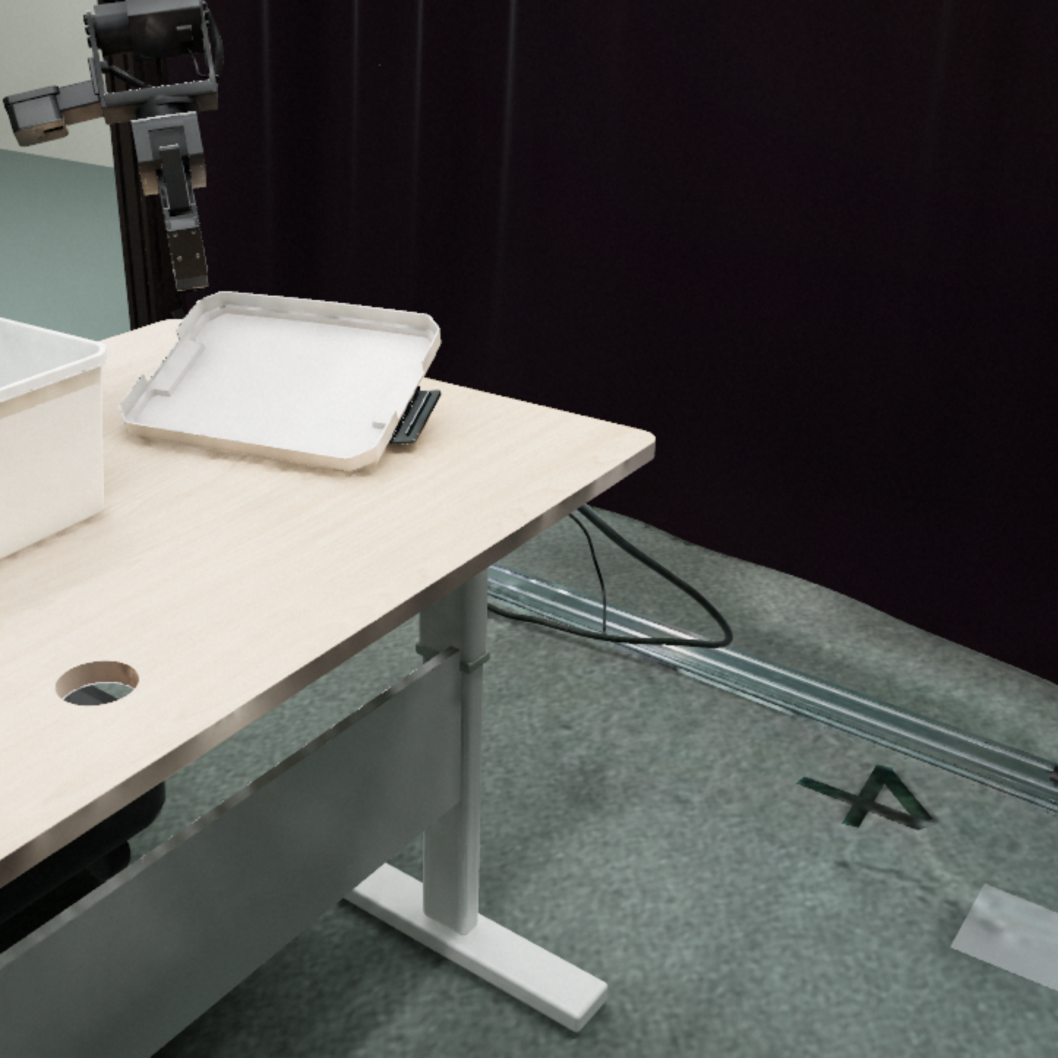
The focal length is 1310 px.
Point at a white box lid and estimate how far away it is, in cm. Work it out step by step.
Position in the image: (303, 375)
Endpoints: (161, 363), (438, 400)
Size in the image = √((438 − 161)² + (400 − 363)²) = 279 px
Physical size ≈ 25.8 cm
Depth = focal length × physical size ÷ size in the image = 1310 × 25.8 ÷ 279 = 121.1 cm
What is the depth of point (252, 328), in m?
1.21
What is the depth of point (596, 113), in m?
2.25
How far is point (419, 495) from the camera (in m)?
1.00
